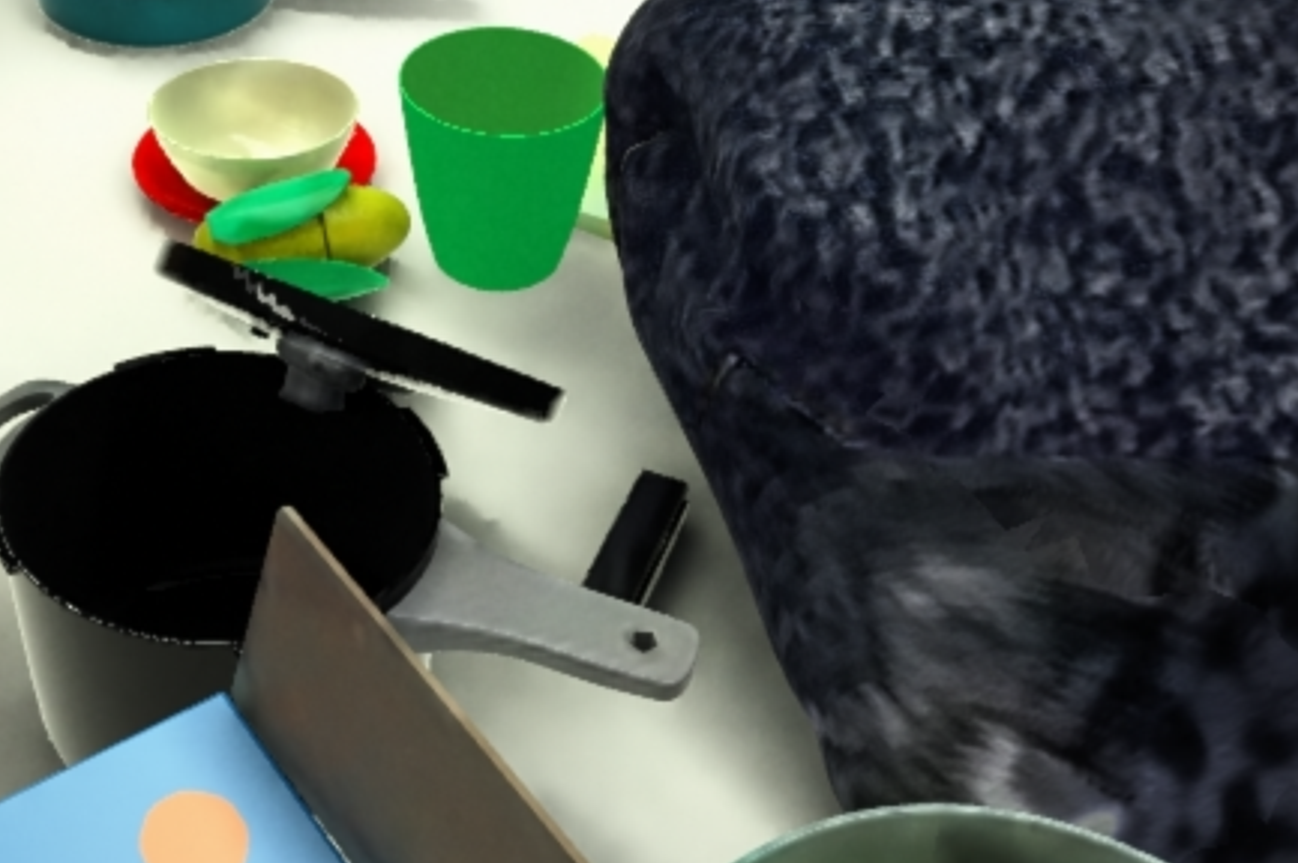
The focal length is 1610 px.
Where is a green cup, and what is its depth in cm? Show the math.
Pixel: (508, 130)
Edges: (502, 27), (502, 290)
Span in the image = 290 − 27 = 263 px
Actual span ≈ 10.1 cm
Depth = focal length × actual span / span in the image = 1610 × 10.1 / 263 = 61.8 cm
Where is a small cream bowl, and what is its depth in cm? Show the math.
Pixel: (250, 145)
Edges: (161, 148), (353, 92)
Span in the image = √((353 − 161)² + (148 − 92)²) = 200 px
Actual span ≈ 8.2 cm
Depth = focal length × actual span / span in the image = 1610 × 8.2 / 200 = 66.0 cm
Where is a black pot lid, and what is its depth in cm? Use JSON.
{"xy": [304, 325], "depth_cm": 39.8}
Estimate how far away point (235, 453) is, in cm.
48.1
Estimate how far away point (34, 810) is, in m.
0.254
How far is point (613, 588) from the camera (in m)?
0.487
